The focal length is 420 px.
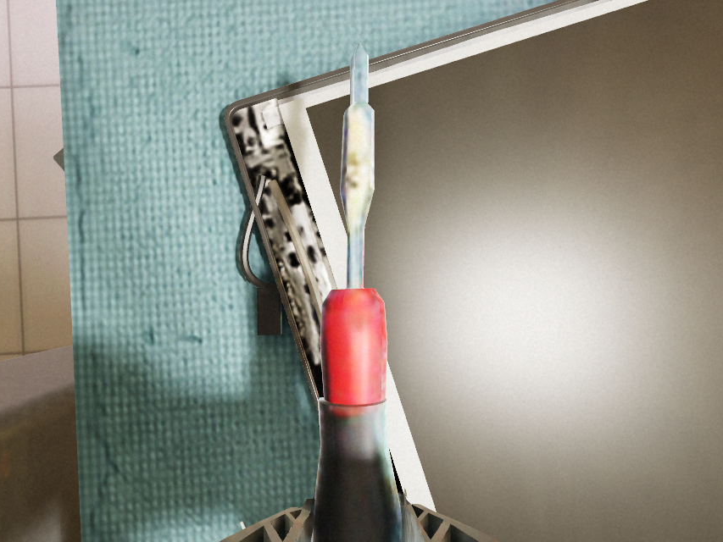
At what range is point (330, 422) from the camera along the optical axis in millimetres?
112

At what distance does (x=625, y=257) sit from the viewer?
16.4 centimetres

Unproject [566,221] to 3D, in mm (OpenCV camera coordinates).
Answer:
(79, -19, 163)

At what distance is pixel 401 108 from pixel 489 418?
12.4 cm

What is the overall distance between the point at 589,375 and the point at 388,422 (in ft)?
0.259

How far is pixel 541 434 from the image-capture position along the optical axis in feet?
0.529

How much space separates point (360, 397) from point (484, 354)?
69 mm

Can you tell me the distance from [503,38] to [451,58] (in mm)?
22

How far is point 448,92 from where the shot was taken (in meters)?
0.163

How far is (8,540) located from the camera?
0.201 metres

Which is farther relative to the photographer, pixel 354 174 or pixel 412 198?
pixel 412 198

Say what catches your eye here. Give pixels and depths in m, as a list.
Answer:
- screwdriver (358, 503): 0.107 m

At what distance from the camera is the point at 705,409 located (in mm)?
163

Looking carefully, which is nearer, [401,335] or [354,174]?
[354,174]

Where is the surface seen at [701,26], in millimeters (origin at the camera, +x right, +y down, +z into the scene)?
(133, -96, 166)

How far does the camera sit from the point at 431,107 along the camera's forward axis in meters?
0.163

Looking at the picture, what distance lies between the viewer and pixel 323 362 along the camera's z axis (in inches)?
4.60
